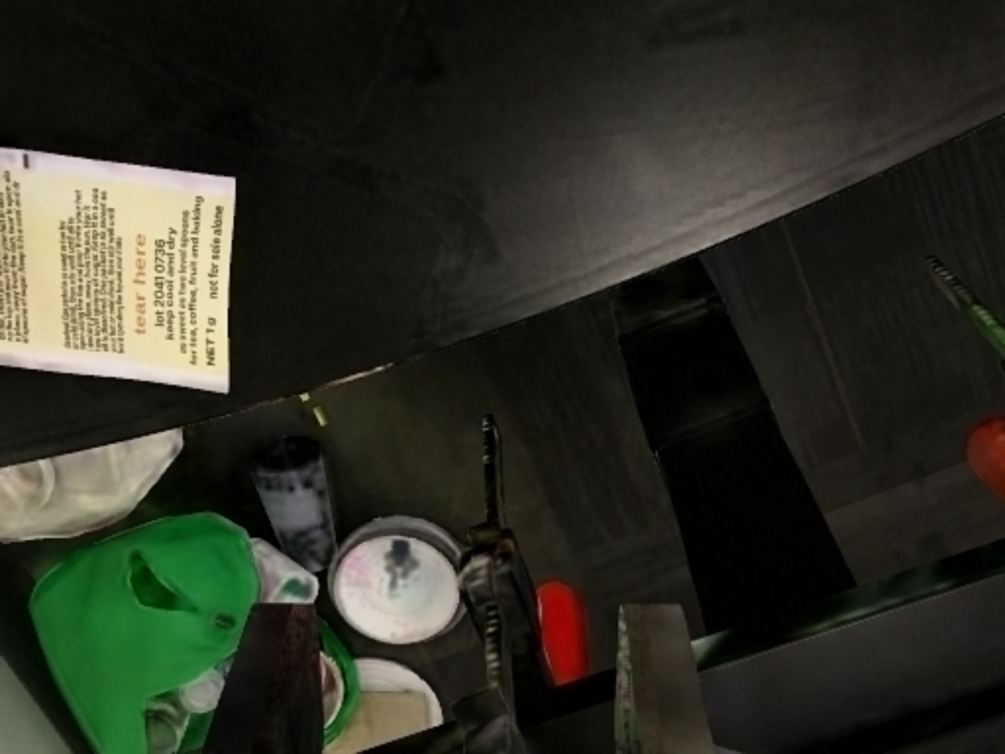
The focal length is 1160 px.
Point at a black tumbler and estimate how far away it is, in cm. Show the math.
Position in the image: (305, 487)
Edges: (277, 438), (321, 569)
Size in pixels = sqrt((321 - 277)^2 + (569 - 438)^2) = 138 px
Actual size ≈ 16.6 cm
Distance from the camera = focal length * actual size / size in pixels = 1160 * 16.6 / 138 = 139.5 cm
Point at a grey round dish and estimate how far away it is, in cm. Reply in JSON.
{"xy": [391, 527], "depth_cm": 143.0}
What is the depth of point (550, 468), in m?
1.411
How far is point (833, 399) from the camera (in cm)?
137.6
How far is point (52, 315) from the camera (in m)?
0.290
